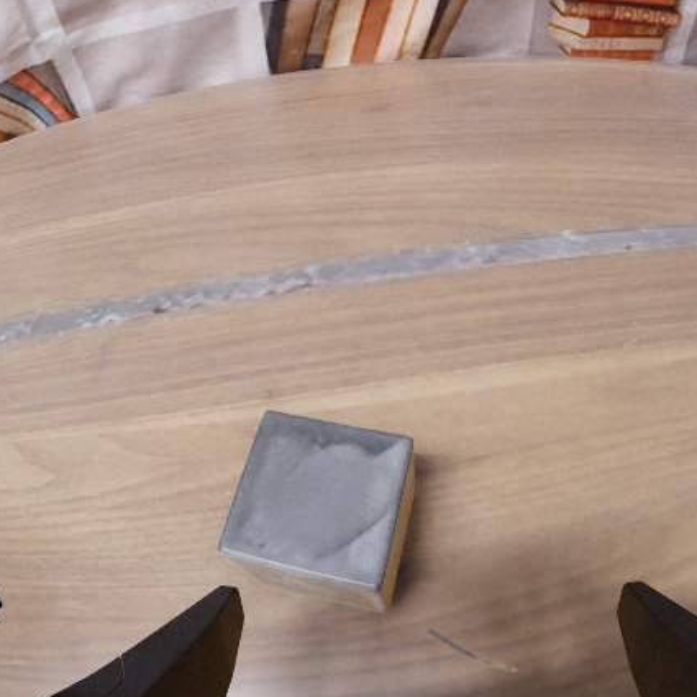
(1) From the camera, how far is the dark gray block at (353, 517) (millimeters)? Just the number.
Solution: 163
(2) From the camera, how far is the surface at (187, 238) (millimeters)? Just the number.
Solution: 328
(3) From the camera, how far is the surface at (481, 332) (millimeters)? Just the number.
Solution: 264
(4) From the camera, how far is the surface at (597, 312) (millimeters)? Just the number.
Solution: 263
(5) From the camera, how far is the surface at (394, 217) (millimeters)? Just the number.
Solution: 319
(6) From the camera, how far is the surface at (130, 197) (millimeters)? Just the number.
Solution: 363
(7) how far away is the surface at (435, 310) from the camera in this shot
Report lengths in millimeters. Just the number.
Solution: 274
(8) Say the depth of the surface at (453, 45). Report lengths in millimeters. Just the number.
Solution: 435
